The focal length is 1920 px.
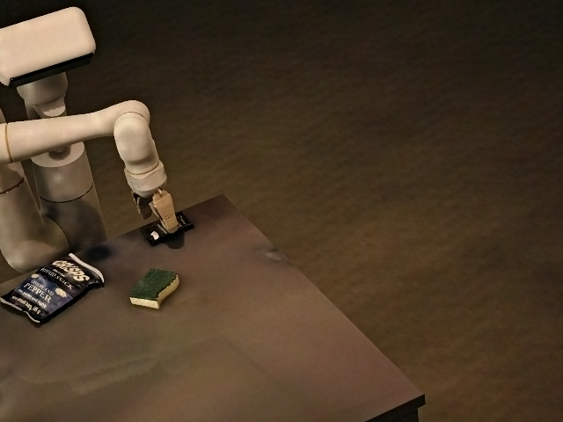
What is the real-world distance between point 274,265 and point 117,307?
369 millimetres

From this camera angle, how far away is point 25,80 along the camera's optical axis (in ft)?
14.332

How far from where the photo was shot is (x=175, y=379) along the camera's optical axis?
4.104 metres

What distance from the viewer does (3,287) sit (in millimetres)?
4449

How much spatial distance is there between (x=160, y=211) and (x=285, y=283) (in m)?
0.337

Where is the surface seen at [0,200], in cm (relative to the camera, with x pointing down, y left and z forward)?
(-2.4, 66.5, 455.1)

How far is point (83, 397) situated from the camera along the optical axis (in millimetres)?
4090

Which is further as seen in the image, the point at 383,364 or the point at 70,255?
the point at 70,255

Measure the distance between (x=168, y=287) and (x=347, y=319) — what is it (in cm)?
42.7

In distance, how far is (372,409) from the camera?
395.0 cm

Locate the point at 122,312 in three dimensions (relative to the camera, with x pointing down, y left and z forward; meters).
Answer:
(0.228, 0.357, 4.318)

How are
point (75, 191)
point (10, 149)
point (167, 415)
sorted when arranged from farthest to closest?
point (75, 191), point (10, 149), point (167, 415)

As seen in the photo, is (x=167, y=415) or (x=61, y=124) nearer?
(x=167, y=415)

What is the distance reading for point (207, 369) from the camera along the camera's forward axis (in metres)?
4.118

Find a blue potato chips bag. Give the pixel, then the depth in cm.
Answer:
(65, 275), 440.0 cm

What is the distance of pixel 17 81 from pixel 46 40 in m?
0.114

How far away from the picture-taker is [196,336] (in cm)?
421.6

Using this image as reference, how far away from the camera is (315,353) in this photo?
411.8cm
